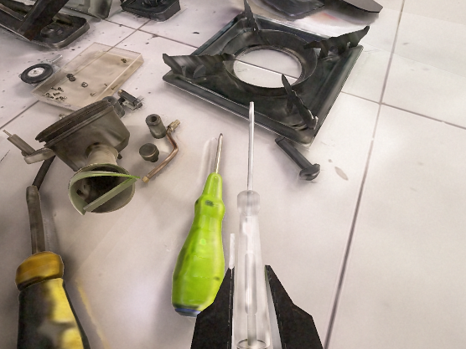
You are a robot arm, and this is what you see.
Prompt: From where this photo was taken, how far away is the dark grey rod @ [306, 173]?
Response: 0.221 metres

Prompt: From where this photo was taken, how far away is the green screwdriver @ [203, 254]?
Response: 0.167 metres

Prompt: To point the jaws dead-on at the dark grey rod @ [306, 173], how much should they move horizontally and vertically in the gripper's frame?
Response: 0.063 metres right; 0.012 metres up

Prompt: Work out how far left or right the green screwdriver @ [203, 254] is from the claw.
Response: 0.033 metres left

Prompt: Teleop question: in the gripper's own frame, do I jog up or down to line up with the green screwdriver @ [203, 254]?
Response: down

